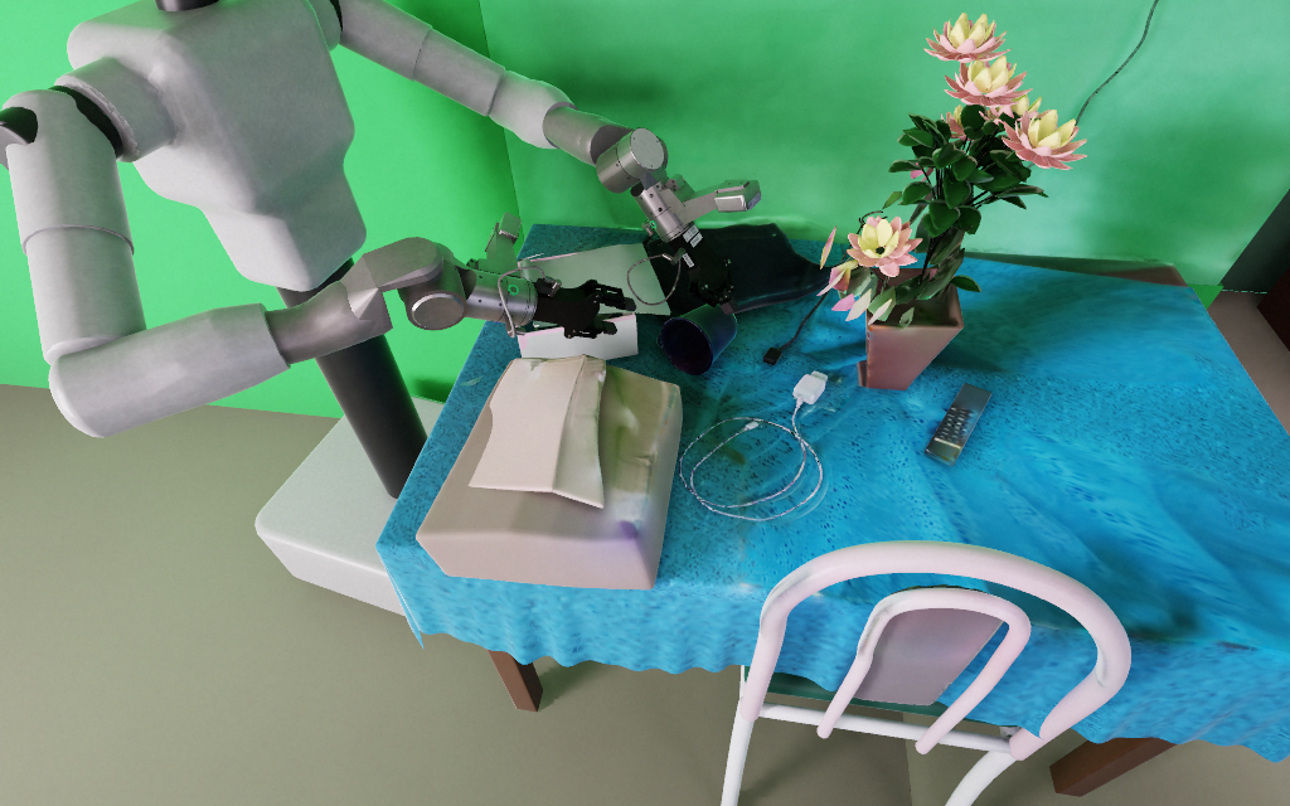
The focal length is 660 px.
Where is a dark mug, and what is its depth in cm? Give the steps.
Position in the image: (702, 346)
Endpoints: (676, 317), (720, 353)
Apparent size = sqrt((720 - 676)^2 + (353 - 317)^2) = 57 px
Physical size: about 9.1 cm
Depth = focal length * physical size / apparent size = 660 * 9.1 / 57 = 105.4 cm
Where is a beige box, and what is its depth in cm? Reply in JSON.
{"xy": [553, 474], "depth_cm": 78.8}
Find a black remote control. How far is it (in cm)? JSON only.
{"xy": [951, 425], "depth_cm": 95.1}
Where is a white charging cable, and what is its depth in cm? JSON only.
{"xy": [799, 402], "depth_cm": 99.6}
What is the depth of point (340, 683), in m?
1.48
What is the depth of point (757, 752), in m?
1.36
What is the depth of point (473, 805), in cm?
130.9
